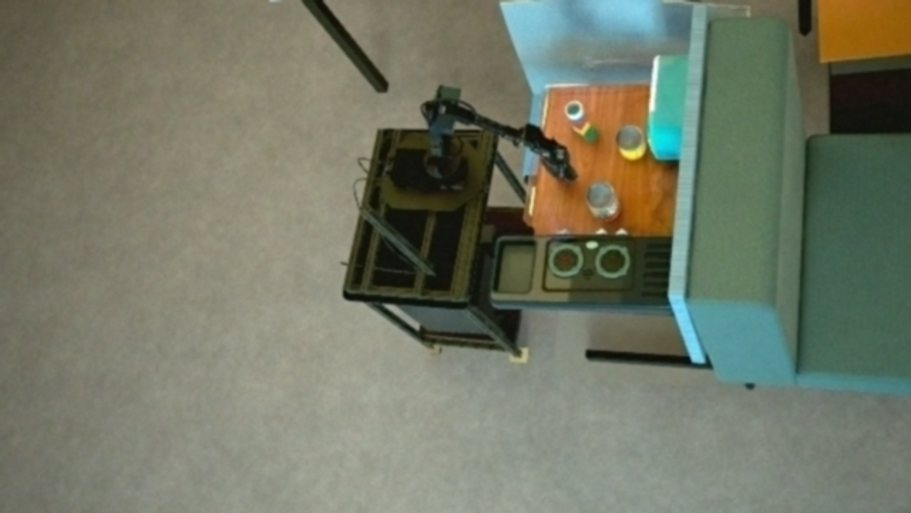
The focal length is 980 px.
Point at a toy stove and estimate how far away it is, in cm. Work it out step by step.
Position in the image: (585, 274)
Edge pixels: (581, 310), (583, 235)
Size in pixels = √((583 - 581)² + (310 - 235)²) = 75 px
Actual size ≈ 18.2 cm
Depth = focal length · actual size / size in pixels = 980 · 18.2 / 75 = 237.8 cm
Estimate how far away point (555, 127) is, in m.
2.510
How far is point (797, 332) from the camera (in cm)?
242.5
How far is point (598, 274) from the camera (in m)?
2.294
